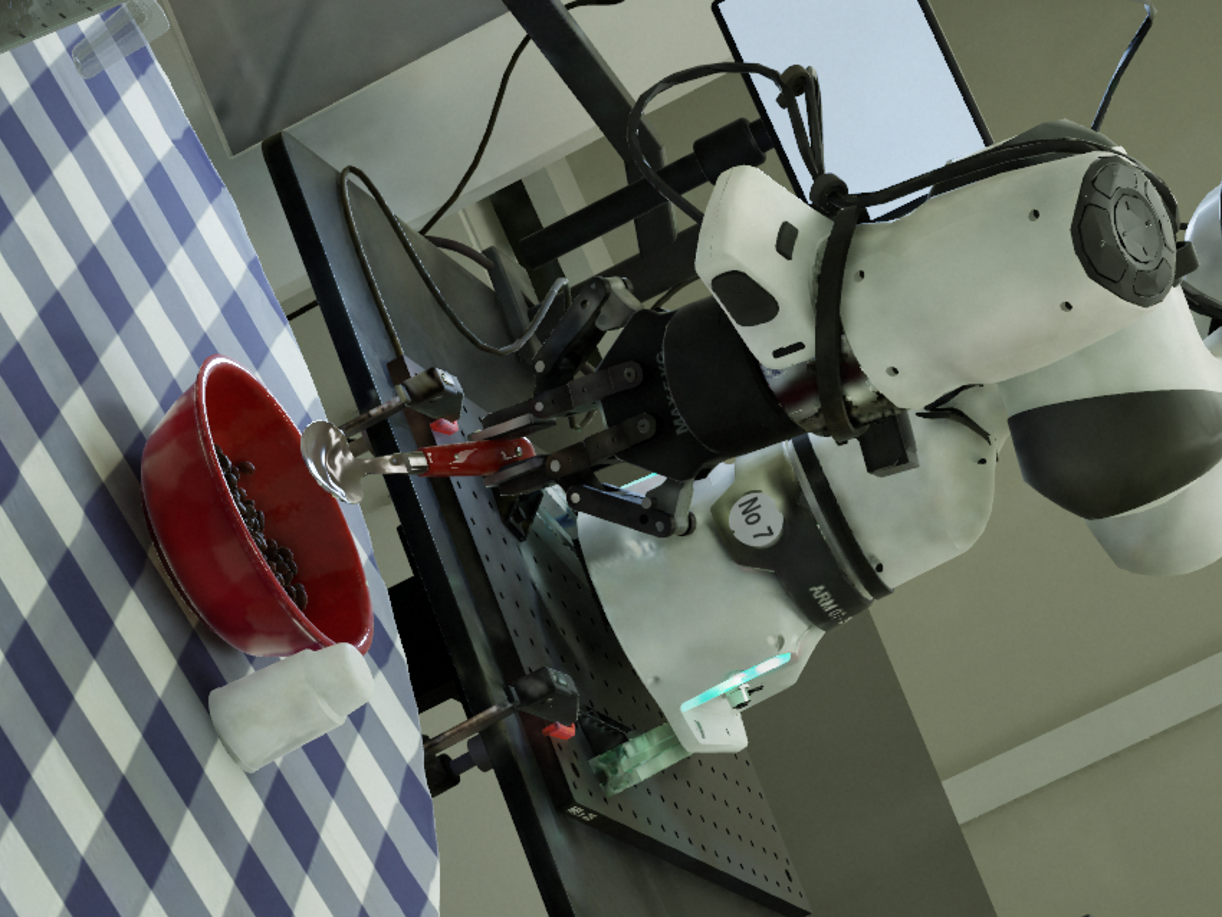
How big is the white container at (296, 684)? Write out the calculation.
Real span ≈ 7.7 cm
Edges: (218, 738), (366, 664)
Span in the image = √((366 - 218)² + (738 - 664)²) = 165 px
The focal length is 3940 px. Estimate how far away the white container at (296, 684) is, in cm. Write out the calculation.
Distance = focal length × real span / span in the image = 3940 × 7.7 / 165 = 183.9 cm
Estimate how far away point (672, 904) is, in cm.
241.5
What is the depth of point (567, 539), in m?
2.494
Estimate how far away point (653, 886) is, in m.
2.395
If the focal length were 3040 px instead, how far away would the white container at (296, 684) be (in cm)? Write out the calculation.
Distance = focal length × real span / span in the image = 3040 × 7.7 / 165 = 141.9 cm
